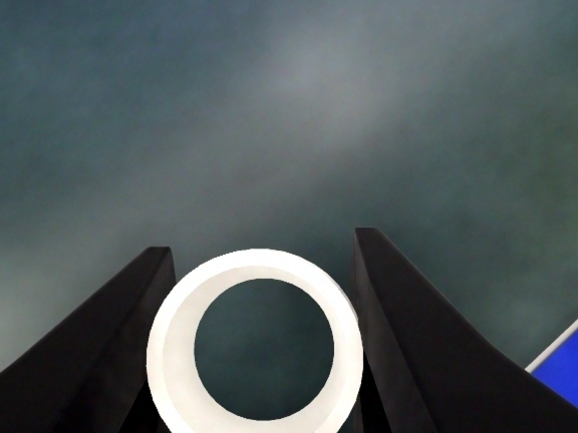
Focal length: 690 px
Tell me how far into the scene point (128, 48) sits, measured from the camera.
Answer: The range from the camera to point (128, 48) is 5.3 in.
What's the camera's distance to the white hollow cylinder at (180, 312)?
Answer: Seen from the camera, the white hollow cylinder at (180, 312) lies at a depth of 2.9 in.
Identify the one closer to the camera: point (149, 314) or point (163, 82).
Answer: When point (149, 314) and point (163, 82) are compared by distance to the camera, the closer is point (149, 314).
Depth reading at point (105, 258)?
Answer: Looking through the camera, point (105, 258) is about 5.1 in away.
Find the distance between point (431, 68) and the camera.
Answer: The z-distance from the camera to point (431, 68) is 5.4 in.
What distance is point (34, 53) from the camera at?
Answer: Measured from the camera, point (34, 53) is 5.3 in away.
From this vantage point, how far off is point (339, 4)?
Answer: Seen from the camera, point (339, 4) lies at a depth of 5.4 in.
